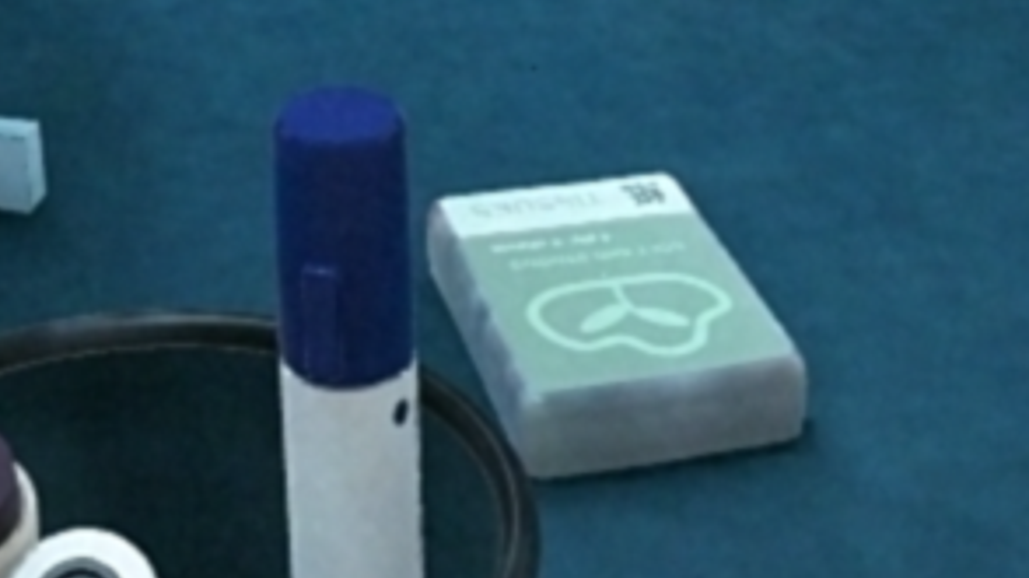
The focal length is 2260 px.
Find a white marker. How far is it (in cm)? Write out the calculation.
Location: (372, 565)
Edges: (290, 548), (419, 542)
Size in pixels = sqrt((419 - 290)**2 + (548 - 542)**2) = 129 px
Physical size ~ 1.5 cm
Distance = focal length * physical size / size in pixels = 2260 * 1.5 / 129 = 26.3 cm
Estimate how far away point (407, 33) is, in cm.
59.7
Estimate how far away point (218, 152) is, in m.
0.542
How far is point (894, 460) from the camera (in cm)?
41.7
